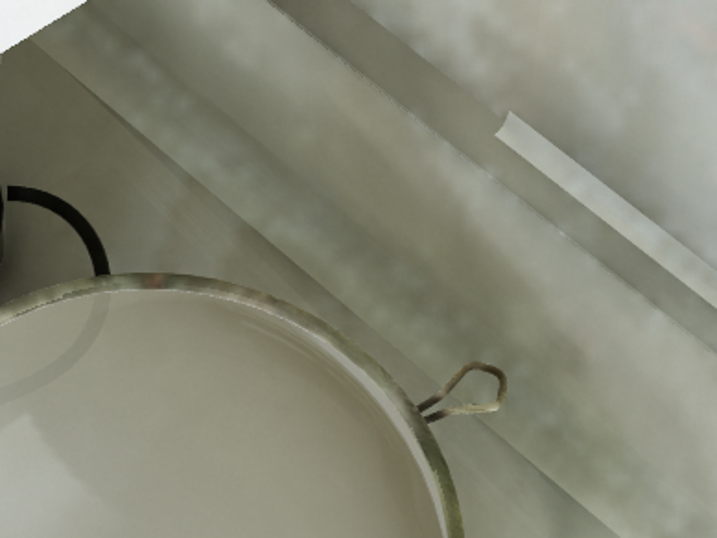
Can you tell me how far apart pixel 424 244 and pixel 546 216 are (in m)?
0.077

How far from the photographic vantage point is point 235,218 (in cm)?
119.0

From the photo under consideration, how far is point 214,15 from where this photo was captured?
1.168 metres

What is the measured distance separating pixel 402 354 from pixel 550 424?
0.199 feet

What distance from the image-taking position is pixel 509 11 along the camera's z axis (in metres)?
1.065

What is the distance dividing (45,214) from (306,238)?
9.6cm

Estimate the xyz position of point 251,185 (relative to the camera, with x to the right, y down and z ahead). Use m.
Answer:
(-0.039, -0.031, 1.196)

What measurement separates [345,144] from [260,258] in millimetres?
60

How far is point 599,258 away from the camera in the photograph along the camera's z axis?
1.064 metres

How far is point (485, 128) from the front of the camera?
109.9 cm

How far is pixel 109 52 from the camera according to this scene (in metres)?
1.233

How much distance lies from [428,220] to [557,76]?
3.55 inches

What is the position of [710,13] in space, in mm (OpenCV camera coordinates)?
(106, -77, 985)

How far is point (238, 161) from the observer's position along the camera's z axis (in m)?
1.201

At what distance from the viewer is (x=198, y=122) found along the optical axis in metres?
1.211

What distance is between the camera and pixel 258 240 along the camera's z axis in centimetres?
118.3

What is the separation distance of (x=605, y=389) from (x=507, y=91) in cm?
10.6

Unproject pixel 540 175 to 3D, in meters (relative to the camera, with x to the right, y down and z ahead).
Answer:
(0.061, -0.031, 1.086)
